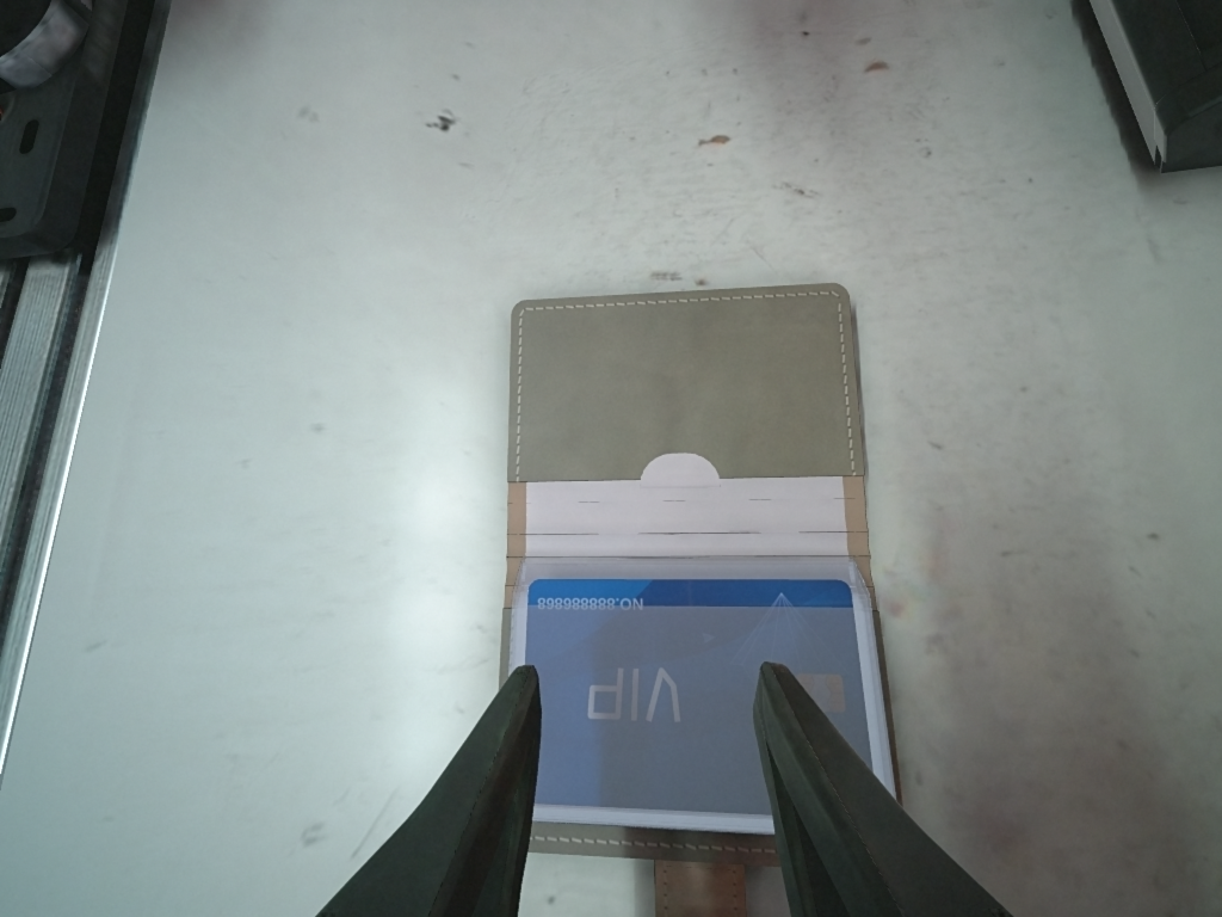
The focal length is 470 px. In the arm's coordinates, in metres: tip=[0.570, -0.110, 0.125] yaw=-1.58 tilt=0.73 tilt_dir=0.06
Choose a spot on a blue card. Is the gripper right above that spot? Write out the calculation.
Blue card: at (728, 594)
Going straight down, the gripper lands at: (645, 657)
Gap right in the picture: about 0.022 m
Gap up in the picture: about 0.015 m
Picture right, in the arm's axes = (cos(yaw), sin(yaw)) = (cos(-1.58), sin(-1.58)) = (-0.009, -1.000)
Picture up, in the arm's axes = (-sin(yaw), cos(yaw)) = (1.000, -0.009)
Move = gap right * picture right + gap up * picture up = 0.022 * (-0.009, -1.000) + 0.015 * (1.000, -0.009) = (0.015, -0.022) m
Goal = tip + move = (0.570, -0.110) + (0.015, -0.022) = (0.585, -0.132) m
Length of the move = sqrt(0.015^2 + (-0.022)^2) = 0.027 m
Lined up (within 0.02 m)? 0.027 >= 0.02, so no
